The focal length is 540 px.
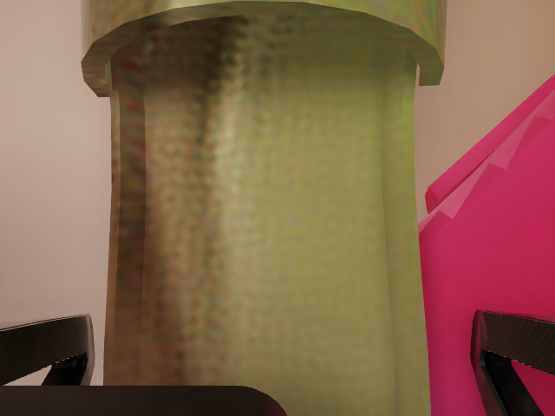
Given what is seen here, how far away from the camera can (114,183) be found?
0.427 ft

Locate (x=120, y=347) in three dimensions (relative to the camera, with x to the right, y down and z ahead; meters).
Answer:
(-0.037, 0.033, 0.126)

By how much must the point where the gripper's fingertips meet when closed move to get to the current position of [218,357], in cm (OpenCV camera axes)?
(-1.6, 0.2, -0.6)

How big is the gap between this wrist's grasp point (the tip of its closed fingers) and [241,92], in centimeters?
6.4

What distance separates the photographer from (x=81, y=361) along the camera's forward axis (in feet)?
0.423

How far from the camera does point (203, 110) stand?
13.7 cm

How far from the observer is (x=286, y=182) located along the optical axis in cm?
13.3

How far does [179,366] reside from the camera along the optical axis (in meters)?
0.130

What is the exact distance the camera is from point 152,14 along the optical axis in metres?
0.094

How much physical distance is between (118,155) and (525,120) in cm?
11.7

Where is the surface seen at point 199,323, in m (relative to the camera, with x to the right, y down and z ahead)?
(-0.019, 0.028, 0.130)

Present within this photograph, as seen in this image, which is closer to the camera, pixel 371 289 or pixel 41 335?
pixel 41 335

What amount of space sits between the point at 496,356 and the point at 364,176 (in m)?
0.053

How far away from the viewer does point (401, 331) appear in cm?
12.3

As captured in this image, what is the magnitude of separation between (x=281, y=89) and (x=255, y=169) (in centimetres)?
2.1

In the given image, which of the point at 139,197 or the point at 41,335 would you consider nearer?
the point at 41,335

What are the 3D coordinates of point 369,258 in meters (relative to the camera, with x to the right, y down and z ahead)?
(0.022, 0.012, 0.129)

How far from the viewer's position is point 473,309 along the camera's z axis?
14.1 cm

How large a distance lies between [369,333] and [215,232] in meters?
0.044

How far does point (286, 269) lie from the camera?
0.130 m

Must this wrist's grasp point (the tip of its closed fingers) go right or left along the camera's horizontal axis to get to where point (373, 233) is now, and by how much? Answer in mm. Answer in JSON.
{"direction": "right", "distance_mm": 21}

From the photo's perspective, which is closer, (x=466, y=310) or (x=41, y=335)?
(x=41, y=335)

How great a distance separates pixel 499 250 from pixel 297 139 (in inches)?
2.41

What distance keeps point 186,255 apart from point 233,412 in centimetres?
8.4
